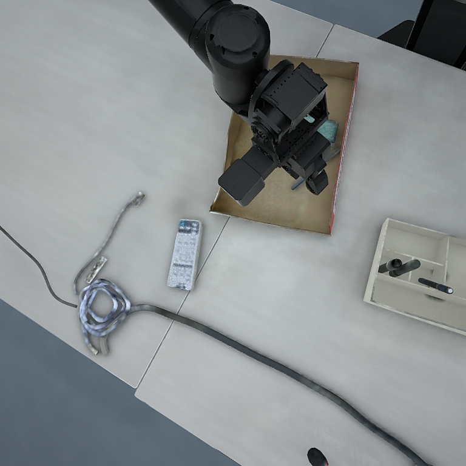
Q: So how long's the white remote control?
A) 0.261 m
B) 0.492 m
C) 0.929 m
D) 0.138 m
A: D) 0.138 m
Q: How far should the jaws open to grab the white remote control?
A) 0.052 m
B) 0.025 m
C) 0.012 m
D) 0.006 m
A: A) 0.052 m
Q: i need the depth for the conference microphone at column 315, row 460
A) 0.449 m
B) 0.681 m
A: B) 0.681 m
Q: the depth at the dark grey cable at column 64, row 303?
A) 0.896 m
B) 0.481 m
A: A) 0.896 m
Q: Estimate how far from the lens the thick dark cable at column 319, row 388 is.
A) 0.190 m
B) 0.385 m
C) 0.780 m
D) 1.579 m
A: C) 0.780 m
